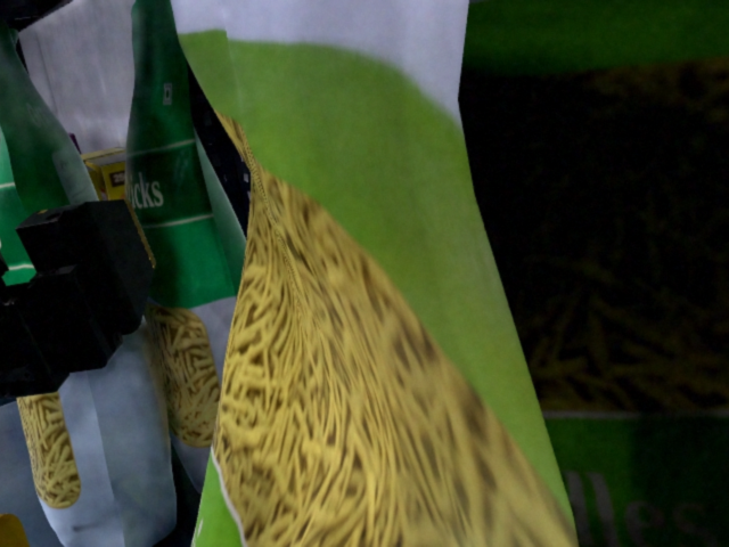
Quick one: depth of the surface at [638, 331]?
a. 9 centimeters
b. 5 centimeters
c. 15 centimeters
c
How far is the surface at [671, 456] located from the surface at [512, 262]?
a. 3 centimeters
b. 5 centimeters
b
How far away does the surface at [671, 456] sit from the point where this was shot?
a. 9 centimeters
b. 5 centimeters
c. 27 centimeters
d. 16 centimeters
d
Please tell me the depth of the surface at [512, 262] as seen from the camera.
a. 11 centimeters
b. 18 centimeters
b
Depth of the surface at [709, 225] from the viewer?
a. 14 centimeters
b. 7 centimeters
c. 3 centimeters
a
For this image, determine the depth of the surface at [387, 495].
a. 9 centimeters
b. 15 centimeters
a
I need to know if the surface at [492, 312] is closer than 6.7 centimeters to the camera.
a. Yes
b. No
a
